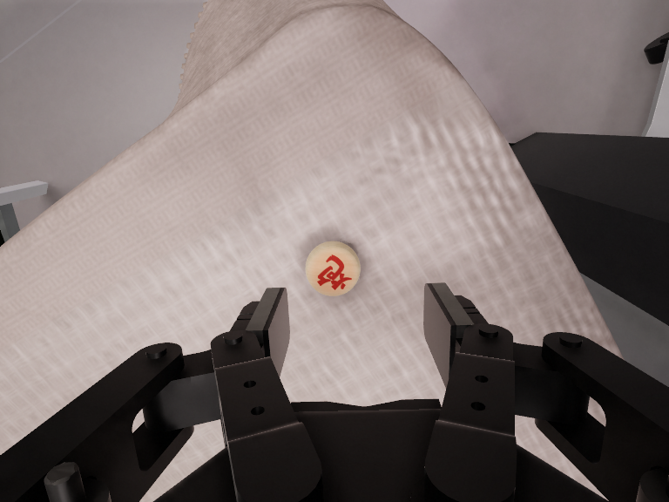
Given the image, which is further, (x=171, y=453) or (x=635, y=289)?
(x=635, y=289)

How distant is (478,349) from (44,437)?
9.3cm

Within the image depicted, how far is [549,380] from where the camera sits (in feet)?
0.342

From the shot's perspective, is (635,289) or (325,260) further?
(635,289)

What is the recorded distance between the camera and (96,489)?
0.077 metres

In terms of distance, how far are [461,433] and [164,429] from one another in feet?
0.254

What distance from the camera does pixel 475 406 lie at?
0.254 ft

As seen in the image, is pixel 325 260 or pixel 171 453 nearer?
pixel 171 453

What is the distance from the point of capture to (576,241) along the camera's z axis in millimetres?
580

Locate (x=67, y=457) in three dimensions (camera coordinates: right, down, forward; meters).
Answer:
(-0.047, 0.036, 0.076)

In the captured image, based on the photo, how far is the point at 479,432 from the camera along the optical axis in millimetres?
66

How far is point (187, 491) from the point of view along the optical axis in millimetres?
68

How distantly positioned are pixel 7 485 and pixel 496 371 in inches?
3.46

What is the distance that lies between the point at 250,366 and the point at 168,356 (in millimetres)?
28

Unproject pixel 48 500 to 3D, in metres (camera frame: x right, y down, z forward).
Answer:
(-0.048, 0.042, 0.072)

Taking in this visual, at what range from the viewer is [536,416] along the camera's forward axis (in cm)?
10.8

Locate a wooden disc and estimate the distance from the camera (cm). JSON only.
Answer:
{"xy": [325, 267], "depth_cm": 18.7}

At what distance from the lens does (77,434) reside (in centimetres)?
8.1
